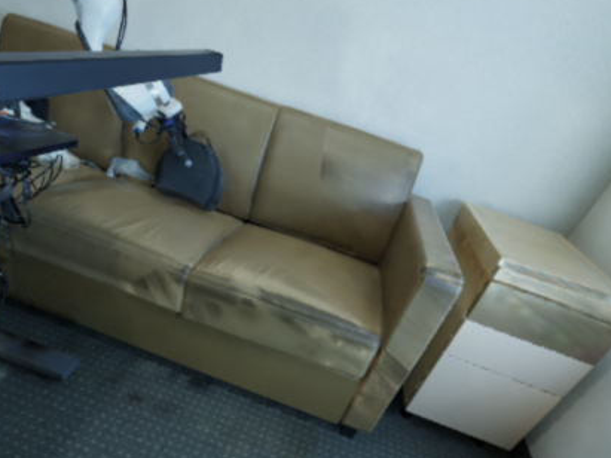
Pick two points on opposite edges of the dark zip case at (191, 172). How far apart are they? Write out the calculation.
True size ≈ 25.3 cm
Endpoints: (181, 200), (206, 135)
Apparent size = √((206 - 181)² + (200 - 135)²) = 70 px
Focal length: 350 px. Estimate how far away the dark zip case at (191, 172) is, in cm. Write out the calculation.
Depth = focal length × true size / apparent size = 350 × 25.3 / 70 = 126.5 cm
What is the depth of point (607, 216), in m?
1.298
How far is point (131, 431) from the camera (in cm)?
104.6
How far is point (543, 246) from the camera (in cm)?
119.6
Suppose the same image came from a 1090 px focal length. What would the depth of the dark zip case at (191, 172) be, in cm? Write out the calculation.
Depth = focal length × true size / apparent size = 1090 × 25.3 / 70 = 394.0 cm
